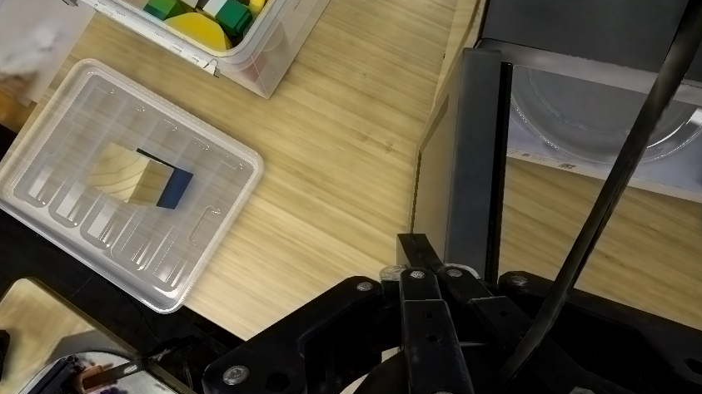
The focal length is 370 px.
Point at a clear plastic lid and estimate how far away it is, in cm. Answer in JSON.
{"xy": [111, 243], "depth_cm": 49.0}
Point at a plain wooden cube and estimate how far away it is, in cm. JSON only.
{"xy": [143, 183], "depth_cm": 39.6}
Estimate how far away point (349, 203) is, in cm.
48.1
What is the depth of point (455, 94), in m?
0.24
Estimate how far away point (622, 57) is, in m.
0.23
